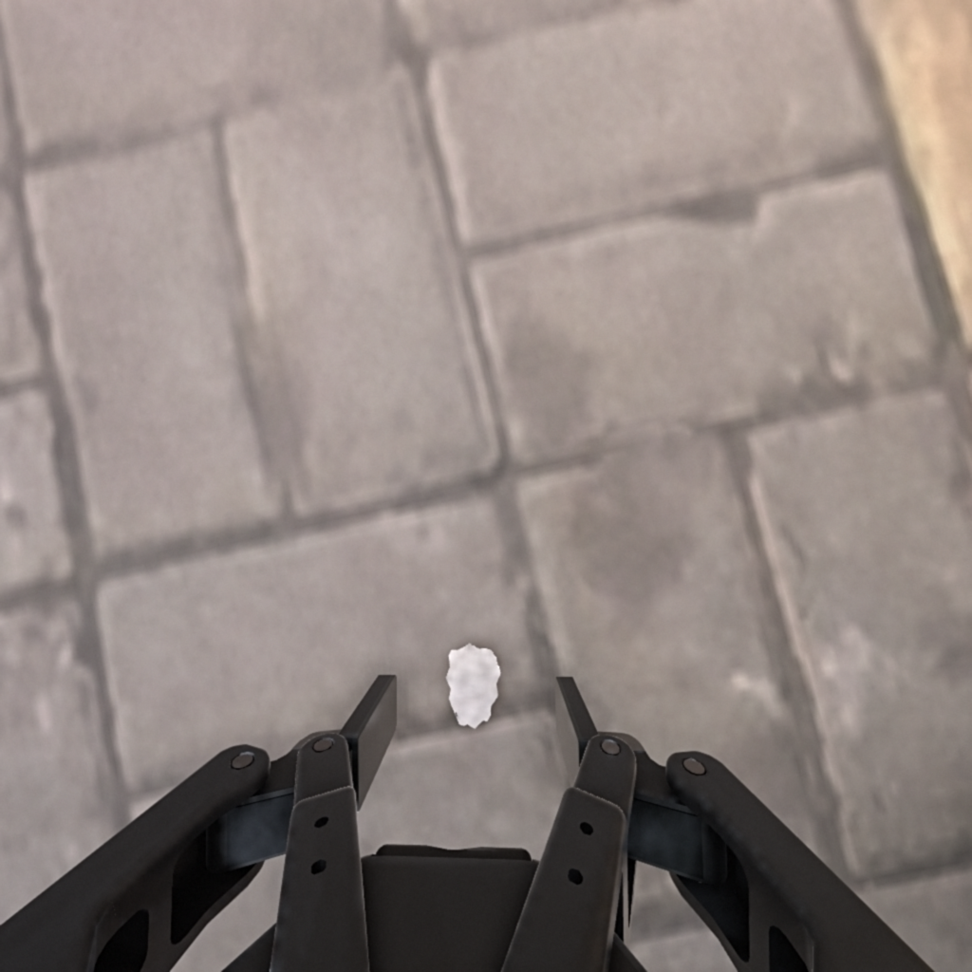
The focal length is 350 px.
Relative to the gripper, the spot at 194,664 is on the left.
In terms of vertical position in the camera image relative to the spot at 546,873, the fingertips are further up.
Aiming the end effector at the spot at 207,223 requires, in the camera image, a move up.
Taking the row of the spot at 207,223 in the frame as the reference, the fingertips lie below it.
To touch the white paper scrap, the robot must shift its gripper 1 centimeter left, 1 centimeter down and 1 centimeter forward.
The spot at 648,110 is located 27 centimeters from the end effector's fingertips.
